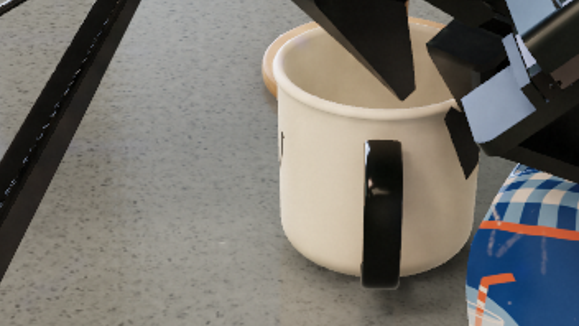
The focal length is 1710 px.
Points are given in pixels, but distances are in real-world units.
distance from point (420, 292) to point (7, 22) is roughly 36.3 centimeters
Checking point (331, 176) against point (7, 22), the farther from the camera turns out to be point (7, 22).
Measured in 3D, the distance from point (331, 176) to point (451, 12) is 21.9 centimeters.
